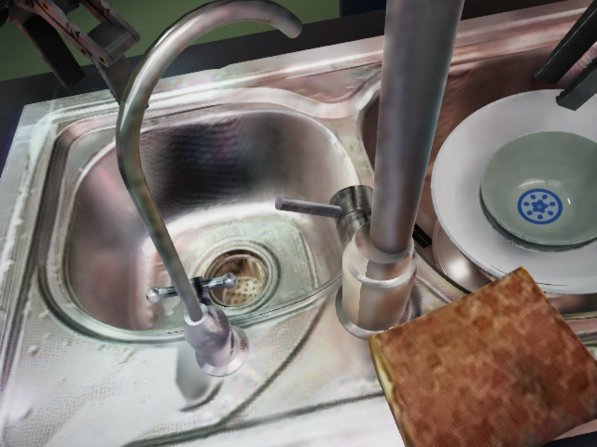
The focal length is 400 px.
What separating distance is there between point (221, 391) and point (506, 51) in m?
0.482

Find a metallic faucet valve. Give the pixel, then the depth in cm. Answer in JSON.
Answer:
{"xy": [337, 209], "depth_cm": 27.2}

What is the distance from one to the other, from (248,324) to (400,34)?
0.235 metres

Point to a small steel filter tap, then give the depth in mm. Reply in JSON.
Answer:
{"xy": [215, 332], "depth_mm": 242}

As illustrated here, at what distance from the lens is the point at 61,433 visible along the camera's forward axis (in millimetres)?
265

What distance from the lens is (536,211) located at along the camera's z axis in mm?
393

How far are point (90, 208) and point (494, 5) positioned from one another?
1.799 feet

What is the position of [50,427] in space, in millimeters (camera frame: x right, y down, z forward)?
(-164, 136, 267)

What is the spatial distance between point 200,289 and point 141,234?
309 millimetres

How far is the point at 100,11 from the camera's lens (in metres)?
0.281

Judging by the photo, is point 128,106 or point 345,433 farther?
point 345,433

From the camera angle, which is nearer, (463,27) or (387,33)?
(387,33)

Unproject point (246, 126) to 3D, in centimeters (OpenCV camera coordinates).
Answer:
(-6.0, -11.4, 47.0)

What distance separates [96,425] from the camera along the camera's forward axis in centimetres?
26.6

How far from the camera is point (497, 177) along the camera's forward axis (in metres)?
0.396

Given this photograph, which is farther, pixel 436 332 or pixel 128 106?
pixel 436 332

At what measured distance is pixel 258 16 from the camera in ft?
0.483

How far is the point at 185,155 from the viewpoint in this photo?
490mm

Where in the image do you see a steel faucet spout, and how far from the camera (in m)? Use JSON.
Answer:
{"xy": [413, 51], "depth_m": 0.124}

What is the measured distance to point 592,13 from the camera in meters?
0.305
